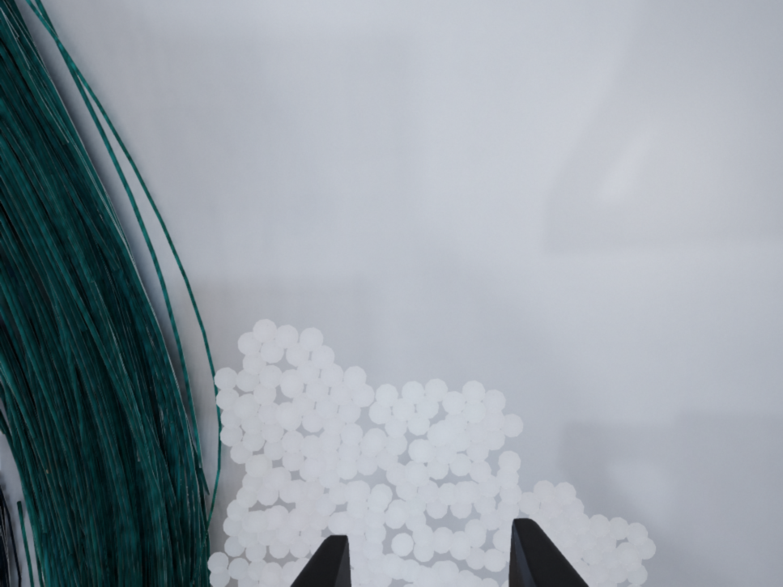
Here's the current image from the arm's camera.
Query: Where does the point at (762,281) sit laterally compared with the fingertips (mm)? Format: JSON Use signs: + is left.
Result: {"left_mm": -77}
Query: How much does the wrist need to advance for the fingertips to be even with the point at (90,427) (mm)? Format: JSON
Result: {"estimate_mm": 61}
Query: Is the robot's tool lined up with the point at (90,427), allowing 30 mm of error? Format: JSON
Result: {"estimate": false}
